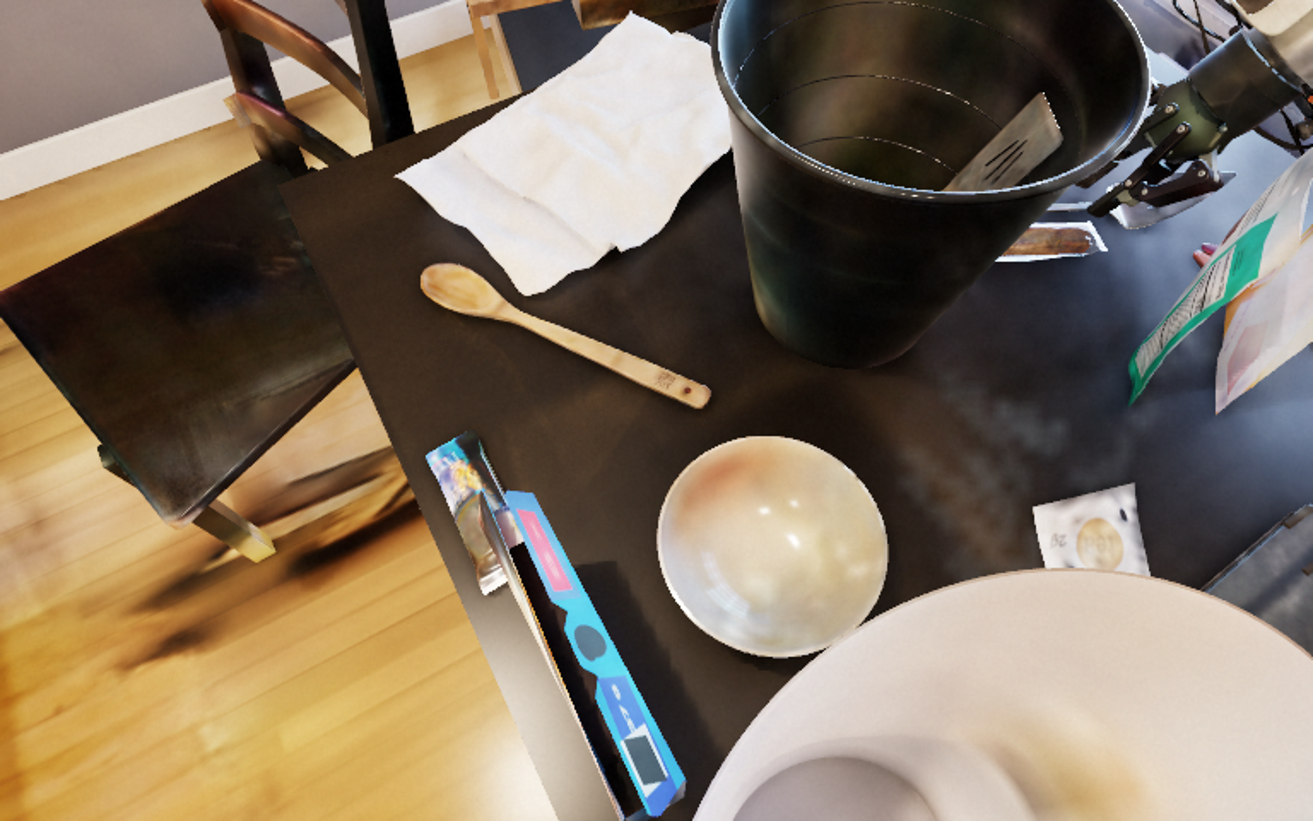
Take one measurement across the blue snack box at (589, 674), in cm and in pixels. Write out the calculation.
True size: about 19.5 cm
Edge pixels: (506, 506), (660, 815)
Apparent size = sqrt((660 - 506)^2 + (815 - 506)^2) = 345 px
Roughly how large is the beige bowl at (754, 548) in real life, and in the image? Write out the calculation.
True size: about 16.5 cm
Edge pixels: (658, 546), (887, 546)
Apparent size = 887 - 658 = 229 px
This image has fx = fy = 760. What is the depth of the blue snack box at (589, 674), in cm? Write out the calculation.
Distance from the camera = focal length * true size / apparent size = 760 * 19.5 / 345 = 43.0 cm
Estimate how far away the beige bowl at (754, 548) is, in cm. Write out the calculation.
Distance from the camera = focal length * true size / apparent size = 760 * 16.5 / 229 = 54.8 cm
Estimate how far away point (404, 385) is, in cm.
68.9
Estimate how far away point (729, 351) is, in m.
0.702
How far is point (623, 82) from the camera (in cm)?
85.5
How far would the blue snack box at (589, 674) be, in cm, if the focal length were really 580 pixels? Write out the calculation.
Distance from the camera = focal length * true size / apparent size = 580 * 19.5 / 345 = 32.8 cm
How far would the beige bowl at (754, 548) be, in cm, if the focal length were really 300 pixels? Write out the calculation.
Distance from the camera = focal length * true size / apparent size = 300 * 16.5 / 229 = 21.6 cm
